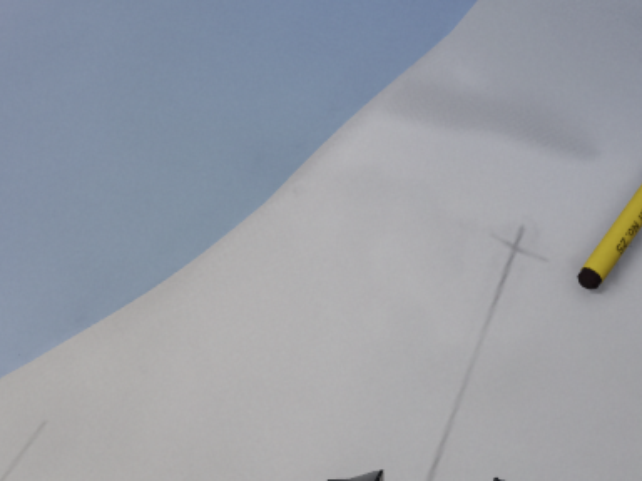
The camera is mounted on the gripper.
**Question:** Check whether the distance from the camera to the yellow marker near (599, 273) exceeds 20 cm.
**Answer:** Yes.

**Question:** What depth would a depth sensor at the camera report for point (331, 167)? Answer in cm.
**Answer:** 36.7 cm.

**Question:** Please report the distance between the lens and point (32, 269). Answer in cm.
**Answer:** 35.7 cm.

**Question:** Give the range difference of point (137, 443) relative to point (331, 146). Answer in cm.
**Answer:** -6.7 cm.

